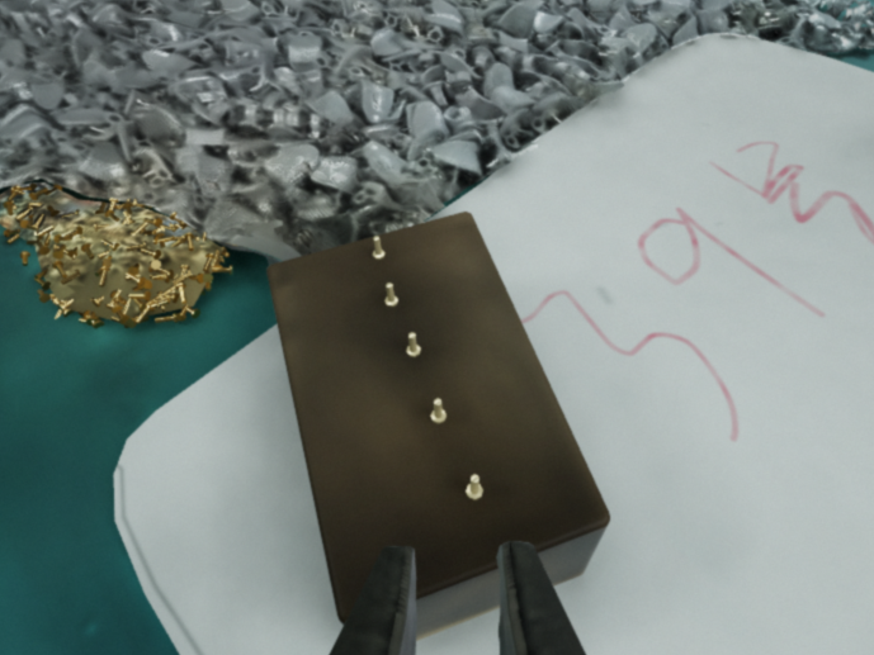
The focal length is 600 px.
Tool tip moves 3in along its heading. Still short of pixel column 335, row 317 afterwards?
Yes
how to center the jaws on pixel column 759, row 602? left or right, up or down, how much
The gripper is lined up with pixel column 759, row 602 once it moves 3.7in right and 3.4in down.
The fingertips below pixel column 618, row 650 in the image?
No.
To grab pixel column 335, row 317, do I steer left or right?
Horizontally, pixel column 335, row 317 is offset from the gripper to the left.
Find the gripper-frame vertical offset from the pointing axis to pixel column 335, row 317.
The up/down move of the end effector in its own frame that lines it up with pixel column 335, row 317 is 0.8in down.
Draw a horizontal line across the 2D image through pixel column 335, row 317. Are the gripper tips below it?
Yes.
